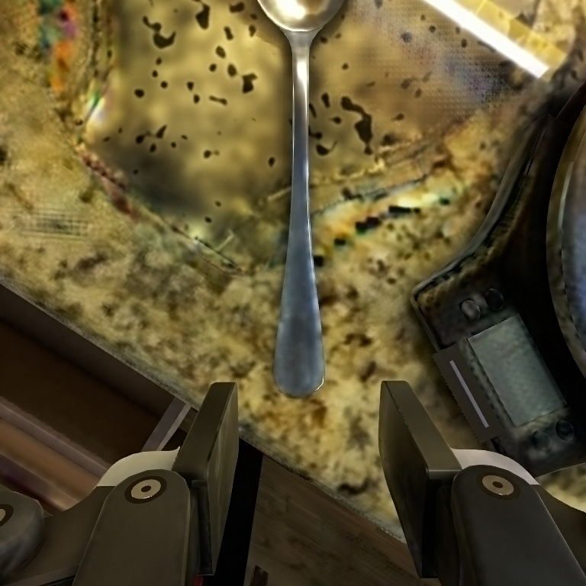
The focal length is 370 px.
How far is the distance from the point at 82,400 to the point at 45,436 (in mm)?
52

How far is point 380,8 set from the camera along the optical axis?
0.478ft

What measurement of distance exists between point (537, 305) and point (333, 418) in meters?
0.088

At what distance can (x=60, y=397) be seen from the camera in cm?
27.8

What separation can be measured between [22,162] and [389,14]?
0.518ft

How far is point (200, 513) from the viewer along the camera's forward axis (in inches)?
2.46

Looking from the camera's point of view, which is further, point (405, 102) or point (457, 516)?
point (405, 102)

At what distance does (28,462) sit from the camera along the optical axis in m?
0.222

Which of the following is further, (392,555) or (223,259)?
(392,555)

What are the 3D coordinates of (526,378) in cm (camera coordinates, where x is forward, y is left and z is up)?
(13.7, -8.7, -3.2)

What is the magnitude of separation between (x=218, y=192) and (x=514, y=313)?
12.2 cm

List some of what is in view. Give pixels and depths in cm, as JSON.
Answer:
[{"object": "silver spoon", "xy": [300, 26], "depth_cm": 14.2}]

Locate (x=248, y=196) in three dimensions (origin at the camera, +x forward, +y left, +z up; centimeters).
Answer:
(14.9, 1.8, 3.9)

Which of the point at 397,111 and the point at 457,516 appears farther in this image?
the point at 397,111

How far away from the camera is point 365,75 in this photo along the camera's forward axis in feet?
0.482

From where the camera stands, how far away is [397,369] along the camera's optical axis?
153mm

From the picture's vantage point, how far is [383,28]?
14.6cm

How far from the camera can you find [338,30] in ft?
0.479
